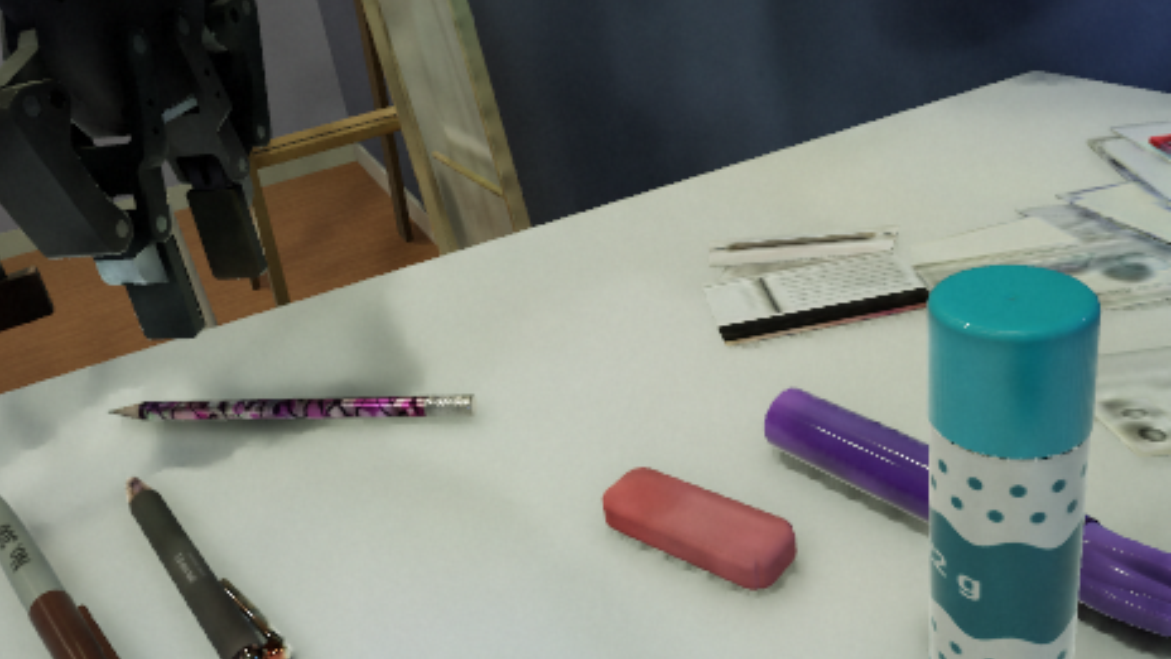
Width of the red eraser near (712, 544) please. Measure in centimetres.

2.2

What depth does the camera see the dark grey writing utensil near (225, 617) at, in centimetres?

26.5

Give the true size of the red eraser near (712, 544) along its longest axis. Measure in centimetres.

5.6

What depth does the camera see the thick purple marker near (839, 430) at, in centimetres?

27.7

